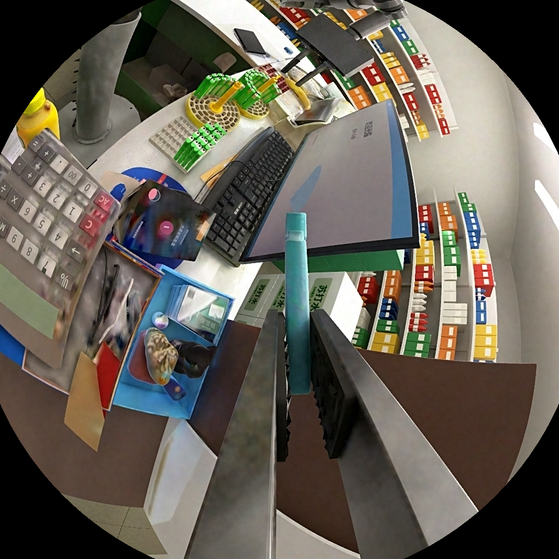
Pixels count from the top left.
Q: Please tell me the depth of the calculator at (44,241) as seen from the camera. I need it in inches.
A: About 3.9 inches.
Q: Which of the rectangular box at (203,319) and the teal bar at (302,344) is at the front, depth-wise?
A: The teal bar.
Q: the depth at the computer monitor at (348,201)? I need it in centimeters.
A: About 25.9 centimeters.
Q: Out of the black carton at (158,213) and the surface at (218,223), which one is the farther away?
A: The surface at (218,223).
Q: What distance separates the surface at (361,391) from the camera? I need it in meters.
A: About 0.033 meters.
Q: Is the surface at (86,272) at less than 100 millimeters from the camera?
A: No.
